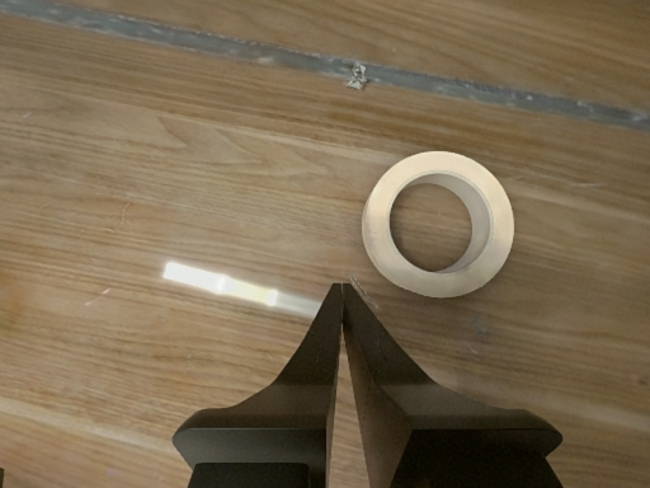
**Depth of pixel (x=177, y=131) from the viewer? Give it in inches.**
Approx. 8.8 inches.

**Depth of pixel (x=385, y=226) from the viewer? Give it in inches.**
Approx. 7.5 inches.

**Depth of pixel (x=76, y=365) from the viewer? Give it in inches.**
Approx. 8.2 inches.

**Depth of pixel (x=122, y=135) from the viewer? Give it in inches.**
Approx. 8.8 inches.

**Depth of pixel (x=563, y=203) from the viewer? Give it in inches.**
Approx. 8.5 inches.

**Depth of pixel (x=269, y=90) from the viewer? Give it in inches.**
Approx. 8.9 inches.

